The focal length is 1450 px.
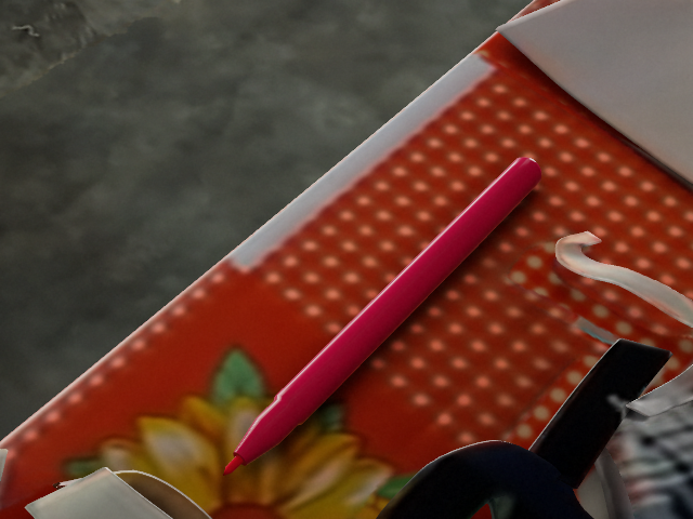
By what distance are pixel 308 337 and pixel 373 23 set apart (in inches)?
47.73

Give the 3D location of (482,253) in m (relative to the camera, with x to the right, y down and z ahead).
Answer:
(0.037, -0.002, 0.394)

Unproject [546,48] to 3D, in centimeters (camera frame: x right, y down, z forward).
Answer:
(6.0, -6.4, 43.6)

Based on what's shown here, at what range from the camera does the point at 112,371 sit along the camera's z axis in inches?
14.62

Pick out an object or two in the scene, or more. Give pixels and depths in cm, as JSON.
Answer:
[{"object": "pink marker pen", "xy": [258, 443], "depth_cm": 34.7}, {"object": "dark navy strap", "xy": [501, 482], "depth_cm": 33.5}, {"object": "white curved strip", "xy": [655, 292], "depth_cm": 36.9}]

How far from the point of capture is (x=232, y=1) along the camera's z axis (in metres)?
1.590

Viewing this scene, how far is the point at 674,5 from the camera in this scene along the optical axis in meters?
0.447

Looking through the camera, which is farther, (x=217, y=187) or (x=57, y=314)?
(x=217, y=187)

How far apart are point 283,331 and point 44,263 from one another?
101.2 cm

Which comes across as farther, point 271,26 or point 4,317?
point 271,26

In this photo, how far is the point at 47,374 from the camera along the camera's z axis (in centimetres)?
127.0

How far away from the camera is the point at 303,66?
151.7 cm

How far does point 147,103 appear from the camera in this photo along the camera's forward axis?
4.889 ft

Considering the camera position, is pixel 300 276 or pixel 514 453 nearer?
pixel 514 453

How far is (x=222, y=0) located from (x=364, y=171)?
121.5 cm

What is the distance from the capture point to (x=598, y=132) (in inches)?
16.58

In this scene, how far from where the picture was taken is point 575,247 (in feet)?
1.262

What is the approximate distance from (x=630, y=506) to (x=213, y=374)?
0.359ft
